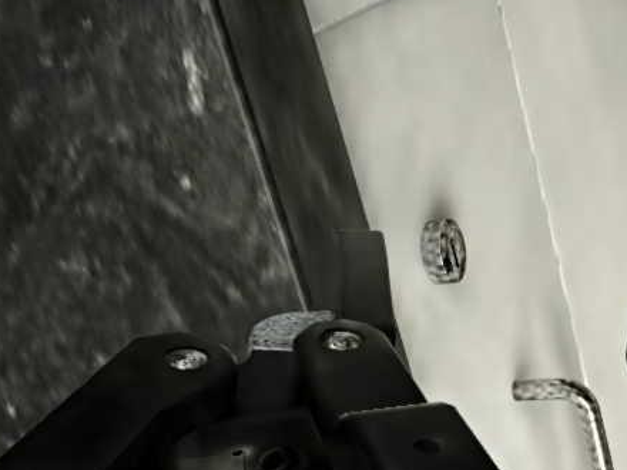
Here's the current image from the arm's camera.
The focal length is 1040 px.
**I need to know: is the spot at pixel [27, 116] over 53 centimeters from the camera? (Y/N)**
N

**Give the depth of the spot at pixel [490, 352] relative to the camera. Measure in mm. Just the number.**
367

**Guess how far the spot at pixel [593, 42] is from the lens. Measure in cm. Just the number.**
52.6

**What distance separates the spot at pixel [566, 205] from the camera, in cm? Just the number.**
46.0

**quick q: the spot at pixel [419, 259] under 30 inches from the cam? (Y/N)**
Y

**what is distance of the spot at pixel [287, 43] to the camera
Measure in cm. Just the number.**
25.7

